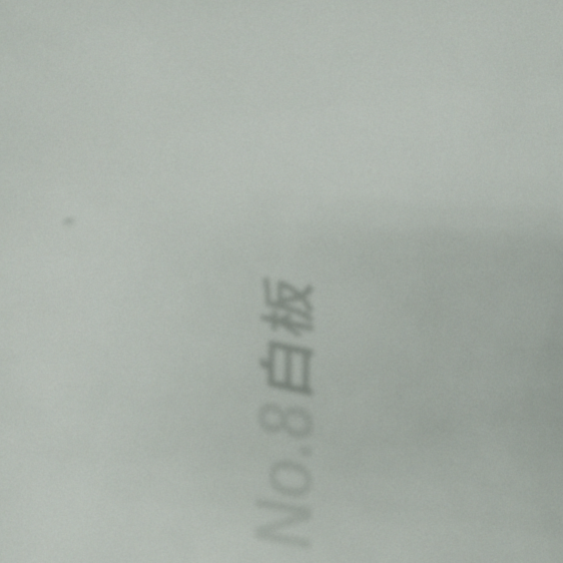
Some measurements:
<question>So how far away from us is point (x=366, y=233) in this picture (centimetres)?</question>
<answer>roughly 9.2 centimetres</answer>
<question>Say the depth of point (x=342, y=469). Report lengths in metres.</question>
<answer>roughly 0.084 metres</answer>
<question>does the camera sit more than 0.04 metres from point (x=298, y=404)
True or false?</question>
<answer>true</answer>
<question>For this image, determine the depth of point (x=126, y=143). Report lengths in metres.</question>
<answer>roughly 0.097 metres</answer>
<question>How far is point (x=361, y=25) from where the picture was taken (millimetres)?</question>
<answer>roughly 102 millimetres</answer>
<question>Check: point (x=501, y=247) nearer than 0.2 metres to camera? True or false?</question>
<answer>true</answer>
